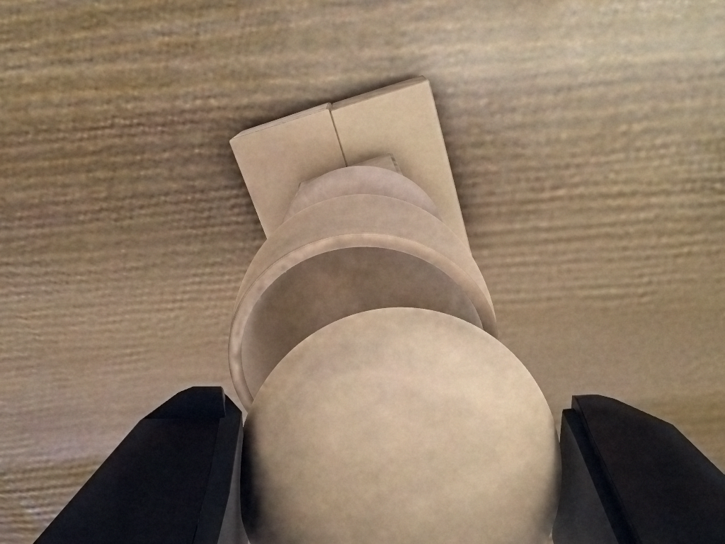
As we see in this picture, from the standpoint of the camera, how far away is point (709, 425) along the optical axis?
23.6cm

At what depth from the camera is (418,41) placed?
18.2 cm

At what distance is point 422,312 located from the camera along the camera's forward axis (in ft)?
0.260

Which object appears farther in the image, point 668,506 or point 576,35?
point 576,35

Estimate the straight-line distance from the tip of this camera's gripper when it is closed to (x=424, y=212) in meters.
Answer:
0.048

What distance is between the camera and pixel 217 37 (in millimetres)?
181

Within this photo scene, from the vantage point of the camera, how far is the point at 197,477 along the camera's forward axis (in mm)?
64

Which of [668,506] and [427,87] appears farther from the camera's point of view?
[427,87]

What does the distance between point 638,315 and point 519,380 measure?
165 millimetres

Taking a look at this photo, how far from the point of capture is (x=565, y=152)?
0.640 ft

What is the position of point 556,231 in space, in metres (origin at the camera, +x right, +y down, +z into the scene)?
(0.065, -0.014, 0.205)

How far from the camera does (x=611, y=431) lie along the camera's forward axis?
0.236 ft

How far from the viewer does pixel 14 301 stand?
0.703ft

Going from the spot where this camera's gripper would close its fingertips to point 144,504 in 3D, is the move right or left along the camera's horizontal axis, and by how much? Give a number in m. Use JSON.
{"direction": "left", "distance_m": 0.026}

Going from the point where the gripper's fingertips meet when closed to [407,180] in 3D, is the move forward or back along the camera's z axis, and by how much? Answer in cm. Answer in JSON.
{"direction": "forward", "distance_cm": 6.5}

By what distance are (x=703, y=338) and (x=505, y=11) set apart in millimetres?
136

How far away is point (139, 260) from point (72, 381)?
58 millimetres

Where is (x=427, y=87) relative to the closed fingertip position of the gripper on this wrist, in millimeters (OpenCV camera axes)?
(13, -77, 89)

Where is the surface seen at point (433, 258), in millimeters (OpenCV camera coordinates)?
(11, -2, 98)

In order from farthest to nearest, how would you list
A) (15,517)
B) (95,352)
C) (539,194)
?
1. (15,517)
2. (95,352)
3. (539,194)

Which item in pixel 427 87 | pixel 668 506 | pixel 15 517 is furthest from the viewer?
pixel 15 517

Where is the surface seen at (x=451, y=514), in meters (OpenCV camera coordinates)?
(0.009, 0.025, 0.063)

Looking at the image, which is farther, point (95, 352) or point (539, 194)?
point (95, 352)

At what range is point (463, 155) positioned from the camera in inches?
7.69

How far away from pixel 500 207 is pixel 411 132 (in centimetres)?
4.4

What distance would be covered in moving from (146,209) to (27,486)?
0.132m
